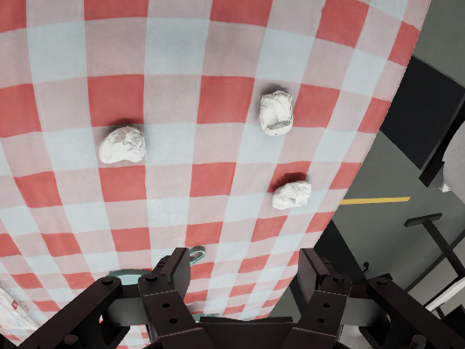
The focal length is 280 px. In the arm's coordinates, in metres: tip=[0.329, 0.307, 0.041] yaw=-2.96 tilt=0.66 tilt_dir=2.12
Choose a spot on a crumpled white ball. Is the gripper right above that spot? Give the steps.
Crumpled white ball: pixel (270, 113)
Going straight down, the gripper lands at: (206, 147)
Offset right in the picture ≈ 0.048 m
Offset up in the picture ≈ 0.036 m
Picture right, in the arm's axes = (cos(yaw), sin(yaw)) = (cos(-2.96), sin(-2.96)) = (-0.984, -0.181)
Picture up, in the arm's axes = (-sin(yaw), cos(yaw)) = (0.181, -0.984)
Move = offset right × picture right + offset up × picture up = 0.048 × (-0.984, -0.181) + 0.036 × (0.181, -0.984) = (-0.041, -0.044) m
Goal = tip + move = (0.329, 0.307) + (-0.041, -0.044) = (0.288, 0.263) m
Distance to move = √((-0.041)² + (-0.044)²) = 0.060 m
Lined up (within 0.02 m)? 0.060 ≥ 0.02, so no
